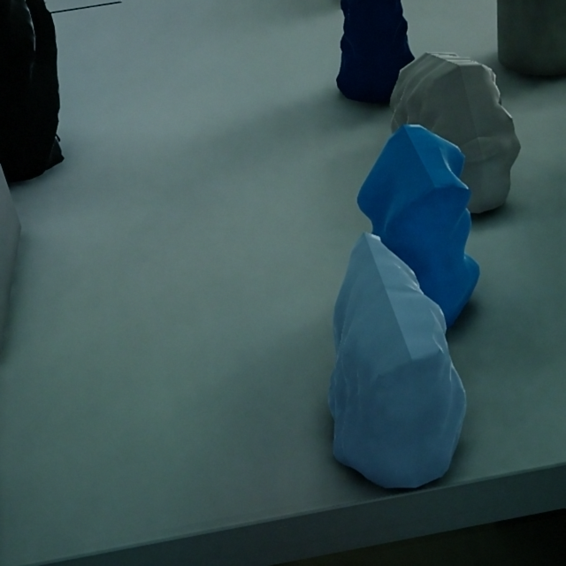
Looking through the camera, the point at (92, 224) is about 18 inches away.
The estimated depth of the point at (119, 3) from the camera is 30 inches.
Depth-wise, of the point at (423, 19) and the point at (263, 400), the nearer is the point at (263, 400).
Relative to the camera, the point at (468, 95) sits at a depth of 17 inches.
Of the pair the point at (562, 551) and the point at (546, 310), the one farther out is the point at (562, 551).
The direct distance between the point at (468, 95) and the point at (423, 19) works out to 10 inches.
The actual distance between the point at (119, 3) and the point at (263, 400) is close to 20 inches.
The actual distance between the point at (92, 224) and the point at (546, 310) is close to 9 inches.
